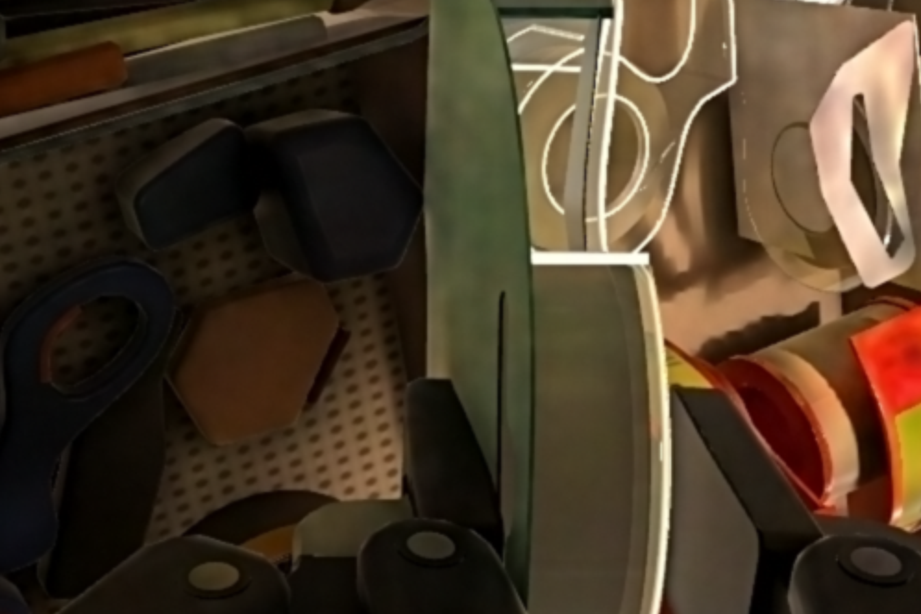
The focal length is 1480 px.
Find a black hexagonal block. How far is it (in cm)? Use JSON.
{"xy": [313, 204], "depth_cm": 33.8}
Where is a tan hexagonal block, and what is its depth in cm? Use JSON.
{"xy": [226, 387], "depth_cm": 37.1}
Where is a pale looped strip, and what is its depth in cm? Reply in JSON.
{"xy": [833, 110], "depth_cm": 34.1}
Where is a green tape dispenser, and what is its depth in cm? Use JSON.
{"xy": [589, 417], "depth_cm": 16.1}
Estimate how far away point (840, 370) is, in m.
0.405
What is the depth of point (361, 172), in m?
0.341
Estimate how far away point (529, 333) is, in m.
0.121
